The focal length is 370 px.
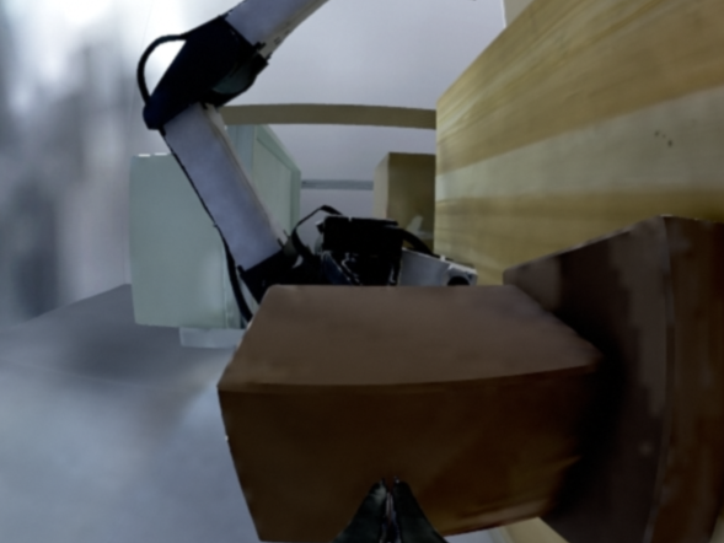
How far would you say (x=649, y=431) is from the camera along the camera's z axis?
10.3cm

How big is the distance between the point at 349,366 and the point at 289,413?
0.093ft

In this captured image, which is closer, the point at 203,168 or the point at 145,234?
the point at 203,168

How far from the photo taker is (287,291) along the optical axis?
209mm

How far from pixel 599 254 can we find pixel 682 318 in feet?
0.171

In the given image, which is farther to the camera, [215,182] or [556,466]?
[215,182]

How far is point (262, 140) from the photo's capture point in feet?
2.756

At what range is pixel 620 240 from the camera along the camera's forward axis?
0.128 meters

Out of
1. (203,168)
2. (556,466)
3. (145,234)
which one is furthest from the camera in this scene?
(145,234)

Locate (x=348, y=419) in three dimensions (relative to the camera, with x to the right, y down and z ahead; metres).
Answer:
(-0.005, 0.052, 0.123)

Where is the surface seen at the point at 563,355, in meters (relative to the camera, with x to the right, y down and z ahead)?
(0.084, 0.037, 0.136)

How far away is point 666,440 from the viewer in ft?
0.308

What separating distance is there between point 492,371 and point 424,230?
646 millimetres

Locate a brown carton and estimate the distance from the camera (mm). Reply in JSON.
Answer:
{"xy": [661, 382], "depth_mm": 100}

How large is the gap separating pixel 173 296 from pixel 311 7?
59.2cm

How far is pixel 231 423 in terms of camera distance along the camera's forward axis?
12.1 cm

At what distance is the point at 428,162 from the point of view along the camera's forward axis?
73.5 centimetres

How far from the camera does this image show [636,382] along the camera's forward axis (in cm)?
11.5
